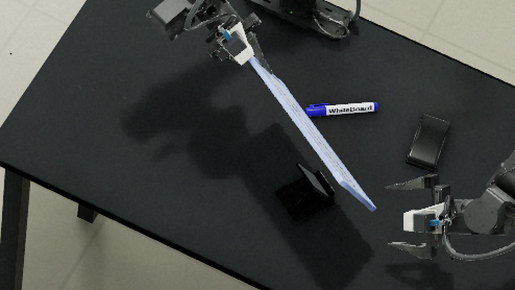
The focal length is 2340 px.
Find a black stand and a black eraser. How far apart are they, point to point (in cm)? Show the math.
Black stand: at (305, 192), depth ≈ 411.4 cm
Black eraser: at (426, 137), depth ≈ 422.8 cm
Gap in the image plane ≈ 23.6 cm
Depth gap = 422.8 - 411.4 = 11.4 cm
Straight-line distance = √(gap in the image plane² + depth gap²) = √(23.6² + 11.4²) = 26.2 cm
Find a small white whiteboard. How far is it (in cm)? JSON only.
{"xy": [308, 124], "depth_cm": 402.7}
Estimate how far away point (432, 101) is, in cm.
430.9
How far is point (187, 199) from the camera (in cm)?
410.9
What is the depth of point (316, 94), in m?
4.284
